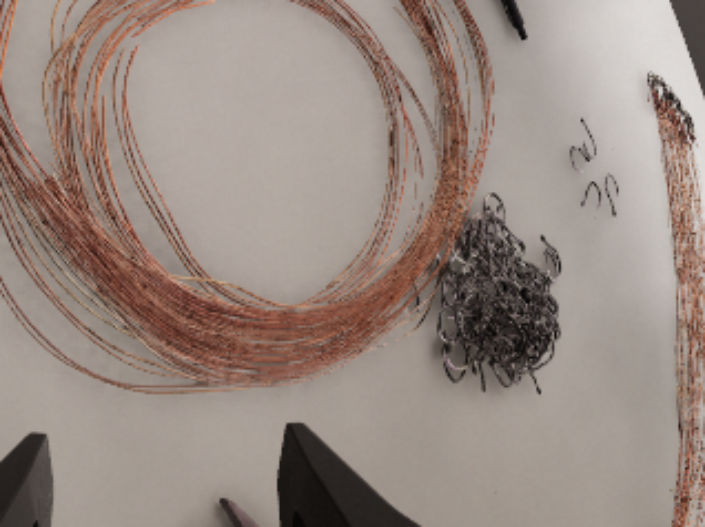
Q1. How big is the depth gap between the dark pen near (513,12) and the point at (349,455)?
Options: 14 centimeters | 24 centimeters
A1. 14 centimeters

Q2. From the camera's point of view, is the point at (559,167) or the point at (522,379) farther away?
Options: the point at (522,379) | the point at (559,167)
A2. the point at (559,167)

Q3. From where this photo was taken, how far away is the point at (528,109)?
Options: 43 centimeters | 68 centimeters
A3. 43 centimeters

